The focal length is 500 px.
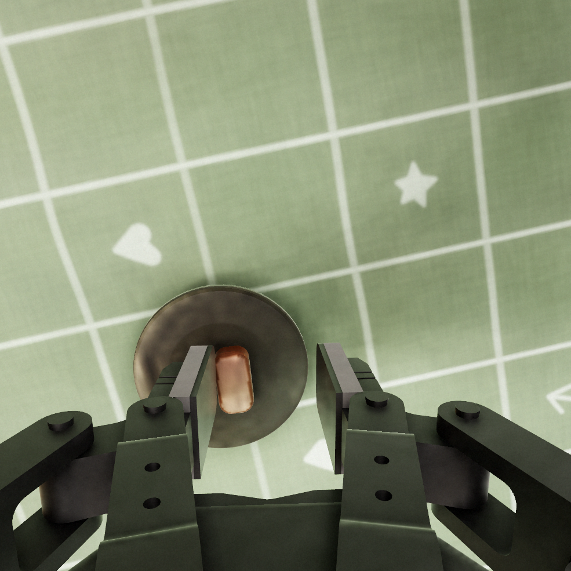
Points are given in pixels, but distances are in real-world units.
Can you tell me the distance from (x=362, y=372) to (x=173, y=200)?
0.277 ft

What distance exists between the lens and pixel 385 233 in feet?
0.582

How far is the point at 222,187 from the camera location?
0.555 feet

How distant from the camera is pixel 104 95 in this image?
6.27 inches

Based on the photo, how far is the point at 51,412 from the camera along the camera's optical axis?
7.25 inches

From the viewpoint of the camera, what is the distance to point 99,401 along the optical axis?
0.606 ft

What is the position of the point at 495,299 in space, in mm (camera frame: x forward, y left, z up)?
(187, -78, -5)

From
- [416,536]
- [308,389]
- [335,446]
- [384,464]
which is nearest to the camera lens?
[416,536]

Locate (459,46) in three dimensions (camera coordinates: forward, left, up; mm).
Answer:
(164, -57, 78)

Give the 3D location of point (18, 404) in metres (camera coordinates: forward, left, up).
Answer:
(0.182, 0.098, -0.044)

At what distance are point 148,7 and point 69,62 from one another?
3.0 centimetres

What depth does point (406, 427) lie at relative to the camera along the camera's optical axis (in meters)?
0.102

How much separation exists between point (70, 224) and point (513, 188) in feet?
0.504

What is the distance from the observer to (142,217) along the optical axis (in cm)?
16.9

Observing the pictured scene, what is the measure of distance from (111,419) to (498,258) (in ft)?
0.508

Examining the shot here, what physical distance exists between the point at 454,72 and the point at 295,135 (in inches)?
2.22

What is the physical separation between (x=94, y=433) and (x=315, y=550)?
0.060 m

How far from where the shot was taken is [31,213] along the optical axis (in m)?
0.166

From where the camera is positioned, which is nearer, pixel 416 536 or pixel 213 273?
pixel 416 536

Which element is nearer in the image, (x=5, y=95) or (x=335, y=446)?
(x=335, y=446)

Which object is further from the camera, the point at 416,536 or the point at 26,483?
the point at 26,483

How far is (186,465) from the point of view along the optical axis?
3.18 inches

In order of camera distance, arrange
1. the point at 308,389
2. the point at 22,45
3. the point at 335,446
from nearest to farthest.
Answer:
1. the point at 335,446
2. the point at 22,45
3. the point at 308,389
